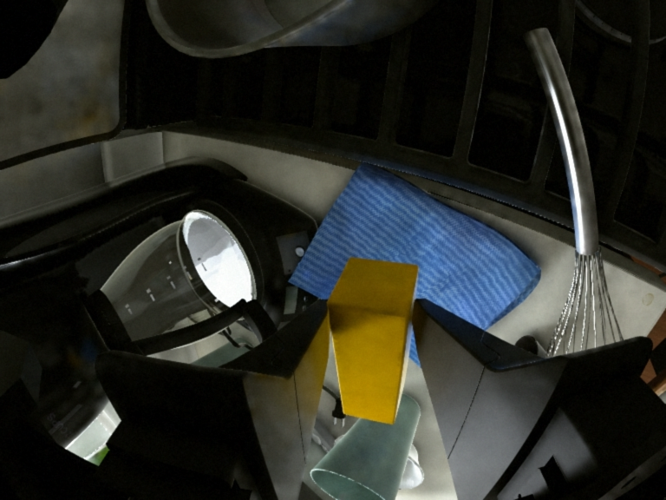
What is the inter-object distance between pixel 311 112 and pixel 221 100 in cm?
12.3

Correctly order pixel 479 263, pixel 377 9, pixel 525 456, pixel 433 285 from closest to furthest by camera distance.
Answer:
pixel 525 456, pixel 377 9, pixel 479 263, pixel 433 285

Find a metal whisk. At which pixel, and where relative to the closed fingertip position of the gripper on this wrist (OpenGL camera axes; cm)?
[577,173], offset (11.3, 6.2, -0.6)

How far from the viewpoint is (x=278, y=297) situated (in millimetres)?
282

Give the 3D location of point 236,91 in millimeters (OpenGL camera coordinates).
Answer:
(-87, 143, -236)

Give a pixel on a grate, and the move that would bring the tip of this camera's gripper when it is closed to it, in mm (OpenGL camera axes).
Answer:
(324, 135), offset (-18, 103, -93)

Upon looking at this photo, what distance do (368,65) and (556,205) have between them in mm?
173

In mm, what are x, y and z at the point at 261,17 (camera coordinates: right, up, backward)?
(-51, 166, -167)

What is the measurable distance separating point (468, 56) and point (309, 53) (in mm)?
150

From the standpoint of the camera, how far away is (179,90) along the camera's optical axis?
269mm

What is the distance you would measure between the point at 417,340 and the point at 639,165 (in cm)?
20.6

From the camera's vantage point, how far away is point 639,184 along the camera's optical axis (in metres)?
0.129

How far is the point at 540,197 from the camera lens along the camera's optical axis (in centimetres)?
14.5

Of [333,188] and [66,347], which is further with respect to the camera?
[333,188]

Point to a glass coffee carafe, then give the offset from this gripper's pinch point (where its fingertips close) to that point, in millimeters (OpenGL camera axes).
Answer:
[205, 285], offset (-125, -8, -140)

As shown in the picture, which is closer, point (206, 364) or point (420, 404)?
point (420, 404)

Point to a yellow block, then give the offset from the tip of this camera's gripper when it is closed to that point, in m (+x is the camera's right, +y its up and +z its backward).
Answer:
(366, 373), offset (0.001, -0.026, -0.003)

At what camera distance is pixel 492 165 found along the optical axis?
18.8 cm

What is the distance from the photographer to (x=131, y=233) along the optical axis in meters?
0.288

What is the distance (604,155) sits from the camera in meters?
0.139

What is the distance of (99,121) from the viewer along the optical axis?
190 mm
